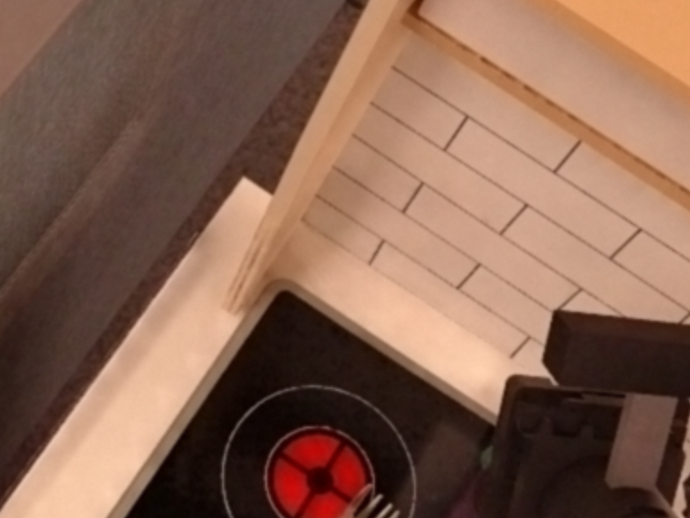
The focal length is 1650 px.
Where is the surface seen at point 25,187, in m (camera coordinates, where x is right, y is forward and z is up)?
(-0.165, 0.848, 0.037)

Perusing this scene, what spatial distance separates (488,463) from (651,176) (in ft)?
0.737

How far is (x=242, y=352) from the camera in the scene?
2.999ft

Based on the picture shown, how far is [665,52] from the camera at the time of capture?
0.528 m

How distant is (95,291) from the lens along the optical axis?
4.421 feet

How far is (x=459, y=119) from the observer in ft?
2.626

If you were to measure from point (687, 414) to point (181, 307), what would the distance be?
291mm

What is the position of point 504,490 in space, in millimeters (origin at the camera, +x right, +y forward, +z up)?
(75, 778, -108)

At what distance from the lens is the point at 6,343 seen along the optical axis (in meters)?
1.090

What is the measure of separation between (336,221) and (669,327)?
0.267 meters

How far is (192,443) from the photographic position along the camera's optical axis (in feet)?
2.908

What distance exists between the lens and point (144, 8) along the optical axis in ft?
2.785

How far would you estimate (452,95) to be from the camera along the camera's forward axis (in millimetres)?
788

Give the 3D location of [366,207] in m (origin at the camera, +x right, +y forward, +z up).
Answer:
(0.012, 0.910, 0.029)

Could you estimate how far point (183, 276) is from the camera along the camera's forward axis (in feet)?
3.042
